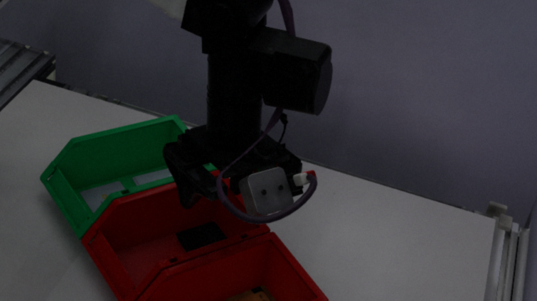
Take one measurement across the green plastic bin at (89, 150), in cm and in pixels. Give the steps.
Real size ≈ 18.6 cm
Edges: (54, 202), (183, 123)
Size in the image = √((183 − 54)² + (202 − 123)²) = 151 px
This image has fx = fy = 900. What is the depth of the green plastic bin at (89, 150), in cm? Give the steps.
Distance from the camera = focal length × real size ÷ size in the image = 900 × 18.6 ÷ 151 = 110.9 cm
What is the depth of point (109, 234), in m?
1.054
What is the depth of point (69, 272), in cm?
104.3
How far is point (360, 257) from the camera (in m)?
1.166
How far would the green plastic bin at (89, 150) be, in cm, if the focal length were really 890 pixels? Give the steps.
Distance from the camera = focal length × real size ÷ size in the image = 890 × 18.6 ÷ 151 = 109.6 cm
